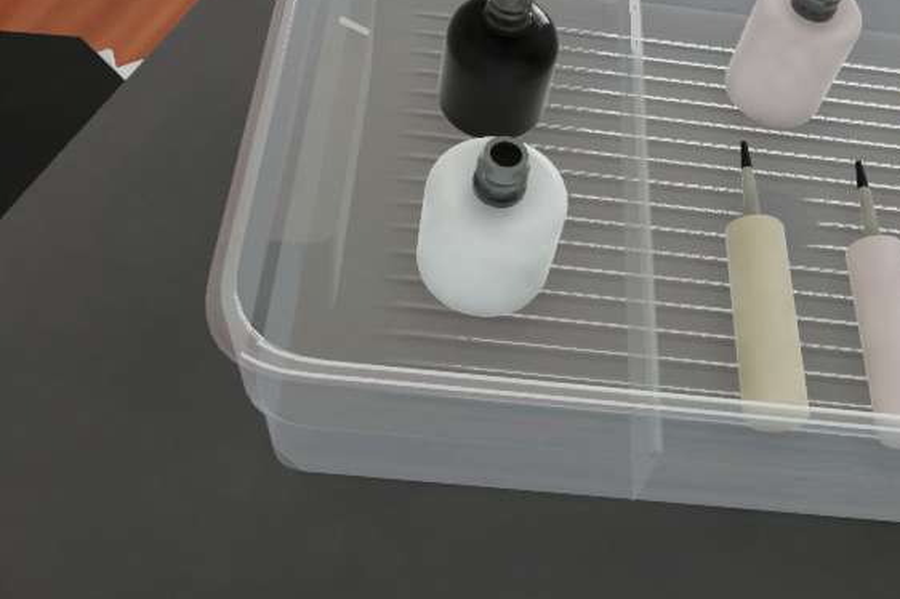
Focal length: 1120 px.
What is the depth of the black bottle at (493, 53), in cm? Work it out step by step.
Actual size: about 3.1 cm
Edges: (443, 47), (555, 62)
Apparent size = sqrt((555 - 443)^2 + (62 - 47)^2) = 113 px
Depth = focal length * actual size / apparent size = 1120 * 3.1 / 113 = 30.7 cm
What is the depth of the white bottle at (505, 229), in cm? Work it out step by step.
Actual size: about 3.4 cm
Edges: (423, 206), (556, 244)
Apparent size = sqrt((556 - 423)^2 + (244 - 206)^2) = 138 px
Depth = focal length * actual size / apparent size = 1120 * 3.4 / 138 = 27.6 cm
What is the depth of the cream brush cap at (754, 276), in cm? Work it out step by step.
Actual size: about 1.5 cm
Edges: (730, 279), (789, 272)
Apparent size = sqrt((789 - 730)^2 + (279 - 272)^2) = 59 px
Depth = focal length * actual size / apparent size = 1120 * 1.5 / 59 = 28.5 cm
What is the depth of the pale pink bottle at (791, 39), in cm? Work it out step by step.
Actual size: about 3.0 cm
Edges: (749, 19), (842, 65)
Apparent size = sqrt((842 - 749)^2 + (65 - 19)^2) = 104 px
Depth = focal length * actual size / apparent size = 1120 * 3.0 / 104 = 32.3 cm
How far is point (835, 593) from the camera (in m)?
0.26
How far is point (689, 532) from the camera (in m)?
0.26
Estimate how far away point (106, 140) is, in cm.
30.5
